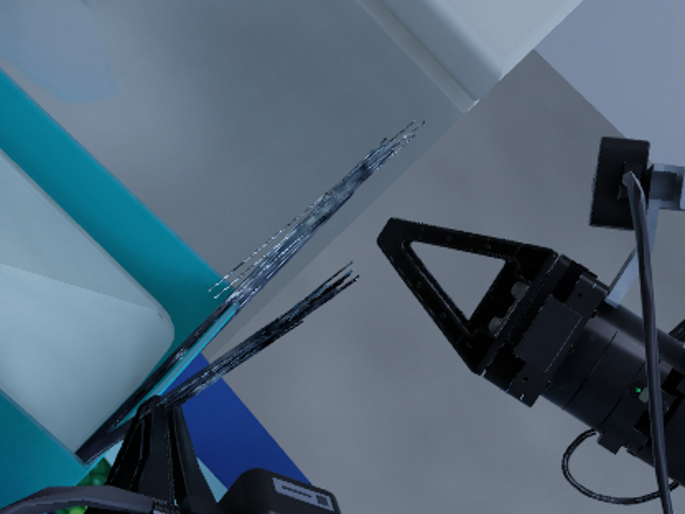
The distance from the camera to the spot at pixel (25, 471) is 0.7 m.
The distance from the camera to the spot at pixel (636, 483) is 2.3 m.
The distance from the camera to the spot at pixel (603, 478) is 2.3 m.
The distance from the camera to the spot at pixel (486, 453) is 2.2 m.
The distance from the camera to the spot at pixel (312, 407) is 2.1 m.
The distance from the camera to the spot at pixel (440, 254) is 2.4 m.
The z-distance from the camera to the spot at pixel (13, 358) is 0.8 m.
